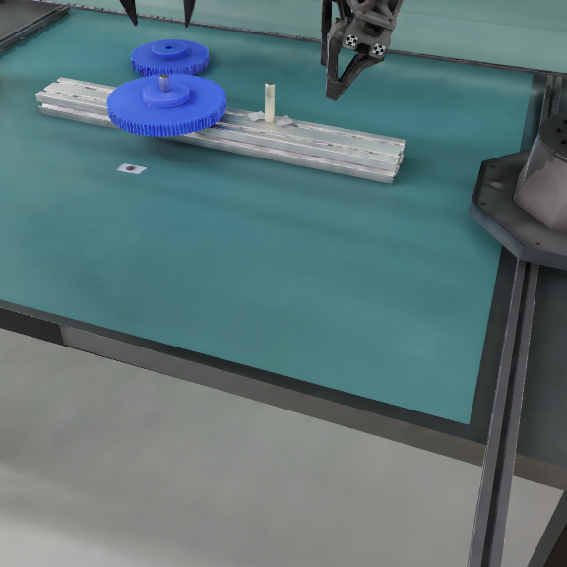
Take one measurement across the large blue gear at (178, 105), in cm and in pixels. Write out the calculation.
Actual size ≈ 15.1 cm
Endpoints: (106, 105), (226, 105)
Size in pixels = 226 - 106 = 120 px
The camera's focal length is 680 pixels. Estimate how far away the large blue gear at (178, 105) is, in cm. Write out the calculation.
Depth = focal length · actual size / size in pixels = 680 · 15.1 / 120 = 85.6 cm
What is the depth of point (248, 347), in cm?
60.7
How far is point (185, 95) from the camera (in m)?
0.857
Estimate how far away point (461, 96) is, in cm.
99.8
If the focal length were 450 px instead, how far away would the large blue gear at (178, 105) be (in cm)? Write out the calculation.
Depth = focal length · actual size / size in pixels = 450 · 15.1 / 120 = 56.6 cm
